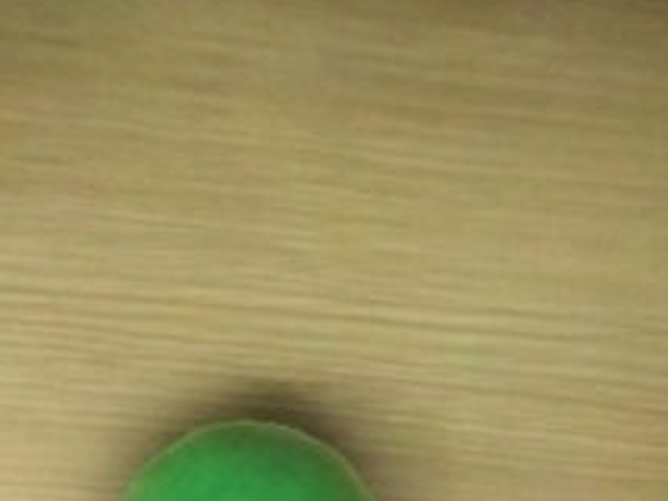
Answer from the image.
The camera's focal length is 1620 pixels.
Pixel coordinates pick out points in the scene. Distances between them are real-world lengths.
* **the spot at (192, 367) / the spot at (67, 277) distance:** 4.5 cm.
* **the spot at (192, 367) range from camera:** 47.7 cm.
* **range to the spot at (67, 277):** 47.1 cm.
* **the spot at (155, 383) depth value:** 47.6 cm.
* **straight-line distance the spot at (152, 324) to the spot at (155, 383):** 1.8 cm.
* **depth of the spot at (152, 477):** 43.6 cm.
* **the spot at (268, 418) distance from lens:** 48.1 cm.
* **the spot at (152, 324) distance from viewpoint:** 47.5 cm.
